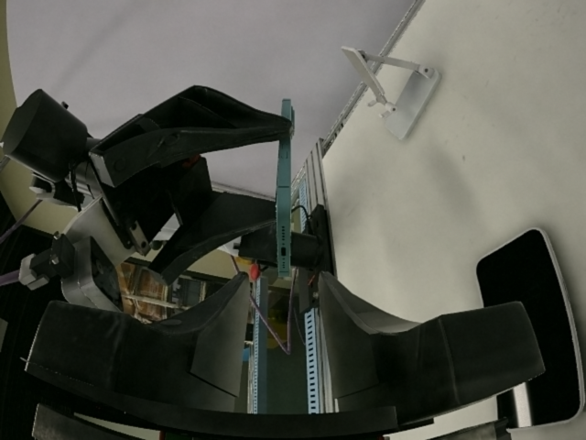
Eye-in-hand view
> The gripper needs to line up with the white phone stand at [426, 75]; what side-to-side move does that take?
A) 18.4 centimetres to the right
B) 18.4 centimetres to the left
A)
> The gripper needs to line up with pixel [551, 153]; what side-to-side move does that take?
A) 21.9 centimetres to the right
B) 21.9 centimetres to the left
A)
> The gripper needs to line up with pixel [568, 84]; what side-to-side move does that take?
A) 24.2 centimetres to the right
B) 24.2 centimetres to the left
A)
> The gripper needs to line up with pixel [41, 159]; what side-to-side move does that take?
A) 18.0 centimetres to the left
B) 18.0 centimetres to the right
A)
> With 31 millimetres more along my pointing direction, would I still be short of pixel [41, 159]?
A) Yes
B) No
A)
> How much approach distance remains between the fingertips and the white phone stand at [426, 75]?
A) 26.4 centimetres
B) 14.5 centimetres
A)
